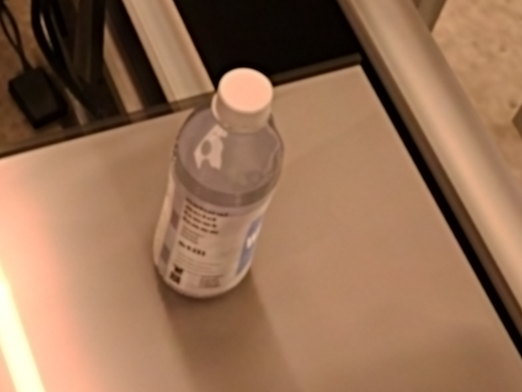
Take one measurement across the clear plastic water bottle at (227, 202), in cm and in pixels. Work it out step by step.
Actual span ≈ 6.1 cm
Endpoints: (167, 188), (264, 212)
Apparent span = √((264 − 167)² + (212 − 188)²) = 100 px
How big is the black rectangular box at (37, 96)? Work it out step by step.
Actual span ≈ 8.8 cm
Endpoints: (22, 74), (54, 121)
Apparent span = √((54 − 22)² + (121 − 74)²) = 57 px
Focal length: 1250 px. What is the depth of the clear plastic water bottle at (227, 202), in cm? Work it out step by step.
Depth = focal length × actual span ÷ apparent span = 1250 × 6.1 ÷ 100 = 76.2 cm
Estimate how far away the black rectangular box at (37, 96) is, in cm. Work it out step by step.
Depth = focal length × actual span ÷ apparent span = 1250 × 8.8 ÷ 57 = 193.0 cm
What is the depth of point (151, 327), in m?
0.831
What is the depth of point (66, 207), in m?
0.870
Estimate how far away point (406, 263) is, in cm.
86.9
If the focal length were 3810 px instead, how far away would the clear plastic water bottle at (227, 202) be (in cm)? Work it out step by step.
Depth = focal length × actual span ÷ apparent span = 3810 × 6.1 ÷ 100 = 232.4 cm
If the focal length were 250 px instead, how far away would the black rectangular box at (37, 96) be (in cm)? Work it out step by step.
Depth = focal length × actual span ÷ apparent span = 250 × 8.8 ÷ 57 = 38.6 cm
